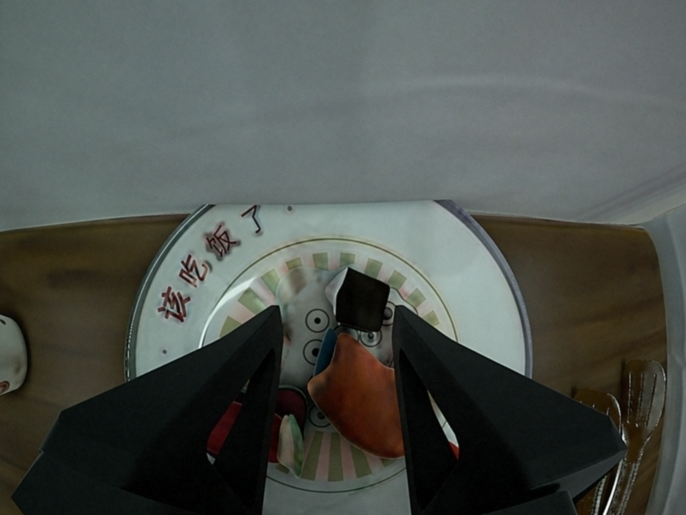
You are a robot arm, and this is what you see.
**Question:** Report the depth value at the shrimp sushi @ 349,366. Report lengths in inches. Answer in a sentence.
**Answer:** Looking through the camera, the shrimp sushi @ 349,366 is about 4.4 inches away.

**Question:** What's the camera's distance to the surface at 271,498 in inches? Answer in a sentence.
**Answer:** From where the picture was taken, the surface at 271,498 is about 4.4 inches away.

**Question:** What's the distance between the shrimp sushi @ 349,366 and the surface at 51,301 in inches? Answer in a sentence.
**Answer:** Going straight from the shrimp sushi @ 349,366 to the surface at 51,301 covers 6.9 inches.

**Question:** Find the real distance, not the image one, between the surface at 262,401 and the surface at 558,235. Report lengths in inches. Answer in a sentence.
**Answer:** The 3D distance between the surface at 262,401 and the surface at 558,235 comes to 8.0 inches.

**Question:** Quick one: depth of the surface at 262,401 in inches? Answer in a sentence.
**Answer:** In this image, the depth of the surface at 262,401 is roughly 3.2 inches.

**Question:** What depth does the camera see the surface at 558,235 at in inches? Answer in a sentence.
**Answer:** The picture puts the surface at 558,235 at a depth of 7.0 inches.

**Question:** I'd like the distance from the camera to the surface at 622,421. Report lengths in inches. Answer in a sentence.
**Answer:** The camera is separated from the surface at 622,421 by 5.8 inches.

